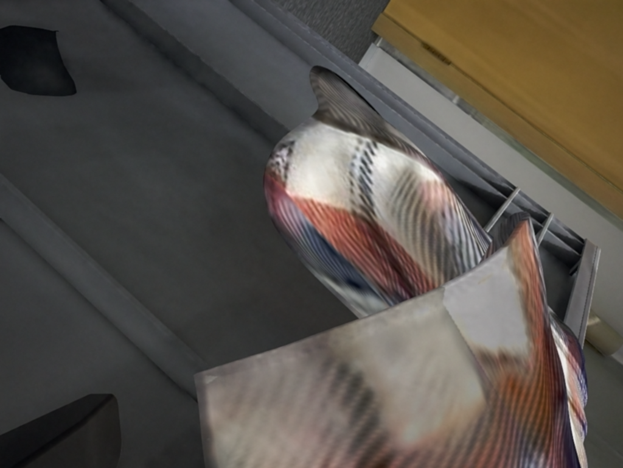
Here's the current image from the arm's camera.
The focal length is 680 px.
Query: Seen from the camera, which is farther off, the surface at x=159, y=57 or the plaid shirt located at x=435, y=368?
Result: surface at x=159, y=57
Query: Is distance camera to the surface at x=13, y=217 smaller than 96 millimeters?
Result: nope
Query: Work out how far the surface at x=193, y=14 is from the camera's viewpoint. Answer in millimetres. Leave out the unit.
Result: 458
